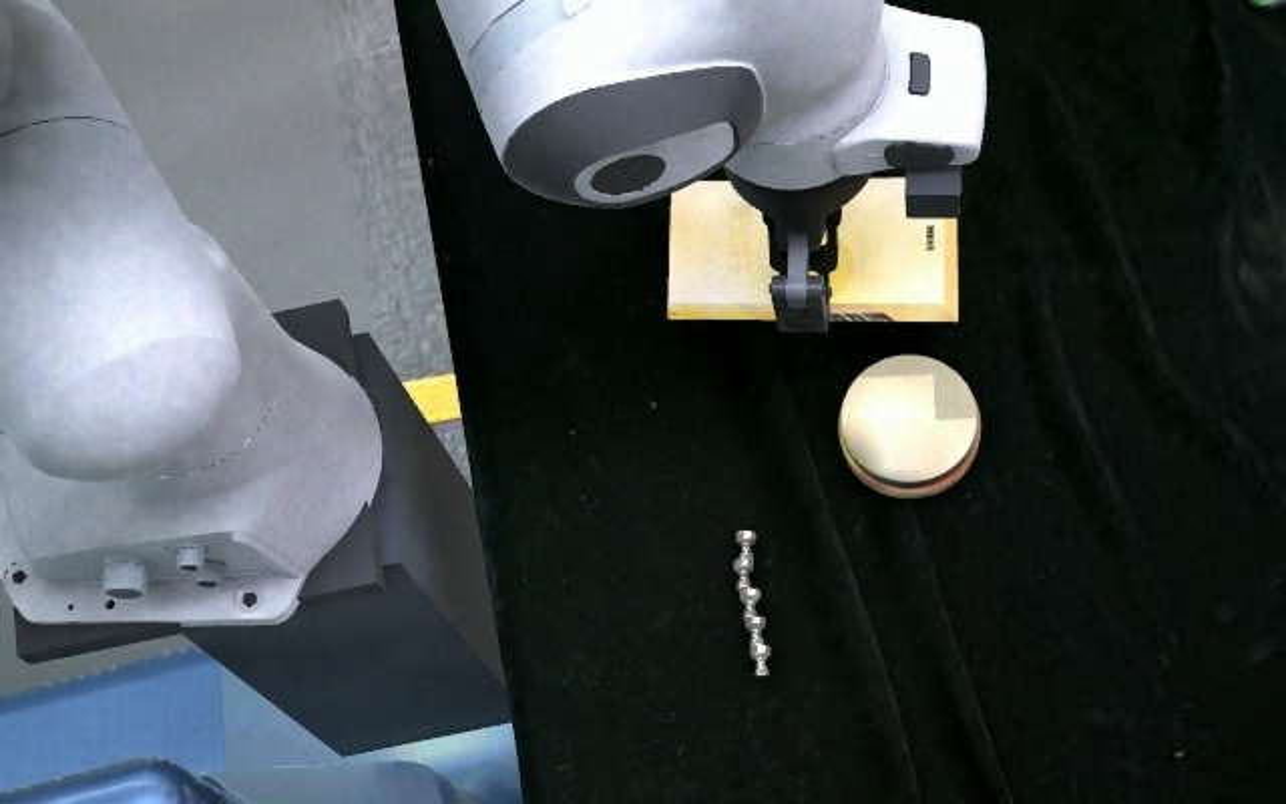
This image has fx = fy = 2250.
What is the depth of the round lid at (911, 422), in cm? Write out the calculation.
Physical size ~ 7.2 cm
Edges: (839, 422), (976, 422)
Size in pixels = 976 - 839 = 137 px
Depth = focal length * physical size / size in pixels = 2250 * 7.2 / 137 = 118.2 cm
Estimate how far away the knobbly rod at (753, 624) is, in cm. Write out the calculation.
Physical size ~ 8.1 cm
Edges: (741, 530), (760, 679)
Size in pixels = sqrt((760 - 741)**2 + (679 - 530)**2) = 150 px
Depth = focal length * physical size / size in pixels = 2250 * 8.1 / 150 = 121.5 cm
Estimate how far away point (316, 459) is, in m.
1.18
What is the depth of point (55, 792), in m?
1.21
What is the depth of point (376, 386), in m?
1.28
